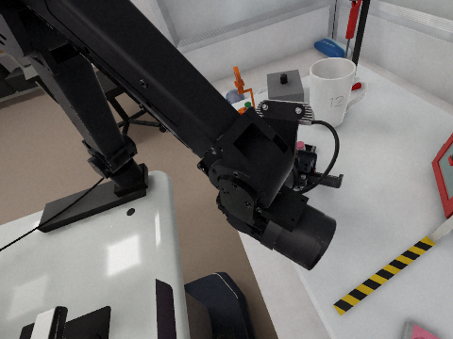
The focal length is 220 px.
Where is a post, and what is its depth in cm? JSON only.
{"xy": [363, 21], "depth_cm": 47.1}
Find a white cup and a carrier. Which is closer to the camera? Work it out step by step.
White cup: pixel (328, 88), depth ≈ 41.3 cm
Carrier: pixel (240, 87), depth ≈ 50.3 cm
Comparison: 41.3 < 50.3
Closer to the camera: white cup
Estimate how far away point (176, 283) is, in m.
0.382
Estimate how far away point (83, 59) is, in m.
0.241
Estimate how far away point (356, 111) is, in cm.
51.6
